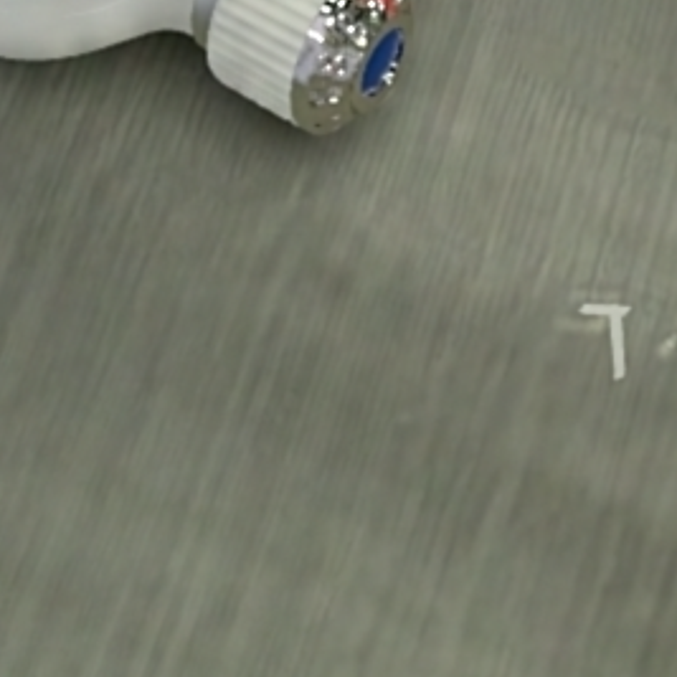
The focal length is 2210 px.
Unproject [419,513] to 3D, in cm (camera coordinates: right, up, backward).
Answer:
(1.6, -3.4, -43.3)

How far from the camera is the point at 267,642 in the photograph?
423 mm

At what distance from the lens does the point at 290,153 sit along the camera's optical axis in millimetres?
460

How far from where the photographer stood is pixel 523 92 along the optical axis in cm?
46.6

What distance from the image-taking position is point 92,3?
0.447 meters

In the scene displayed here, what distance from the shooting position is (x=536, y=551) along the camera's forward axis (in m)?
0.431

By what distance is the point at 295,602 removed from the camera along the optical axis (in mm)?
426

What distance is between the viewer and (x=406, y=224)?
454 millimetres

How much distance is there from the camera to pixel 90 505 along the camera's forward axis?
17.01 inches

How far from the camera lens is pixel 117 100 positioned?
46.3cm

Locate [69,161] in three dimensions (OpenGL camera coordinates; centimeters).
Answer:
(-5.6, 3.7, -45.8)
